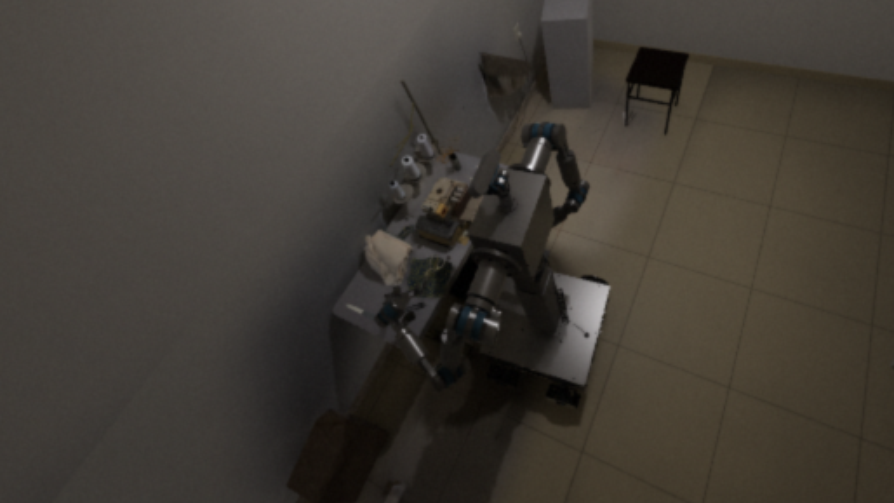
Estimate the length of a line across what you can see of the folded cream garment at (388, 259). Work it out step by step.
Physical size ≈ 23.0 cm
Edge pixels: (363, 248), (406, 267)
Size in the image = √((406 - 363)² + (267 - 248)²) = 47 px
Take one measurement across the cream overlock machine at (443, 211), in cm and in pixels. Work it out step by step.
Physical size ≈ 34.7 cm
Edge pixels: (434, 243), (453, 179)
Size in the image = √((453 - 434)² + (243 - 179)²) = 67 px
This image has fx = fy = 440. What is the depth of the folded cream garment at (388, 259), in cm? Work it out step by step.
Distance = focal length × physical size / size in the image = 440 × 23.0 / 47 = 215.3 cm
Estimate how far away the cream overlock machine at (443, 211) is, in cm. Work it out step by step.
Distance = focal length × physical size / size in the image = 440 × 34.7 / 67 = 227.9 cm
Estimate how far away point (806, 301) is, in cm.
252.1
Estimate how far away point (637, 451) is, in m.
2.296
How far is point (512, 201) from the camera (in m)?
1.383
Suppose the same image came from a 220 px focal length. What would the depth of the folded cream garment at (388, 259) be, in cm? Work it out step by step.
Distance = focal length × physical size / size in the image = 220 × 23.0 / 47 = 107.7 cm
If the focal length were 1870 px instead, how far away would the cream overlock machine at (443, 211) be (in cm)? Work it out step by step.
Distance = focal length × physical size / size in the image = 1870 × 34.7 / 67 = 968.5 cm
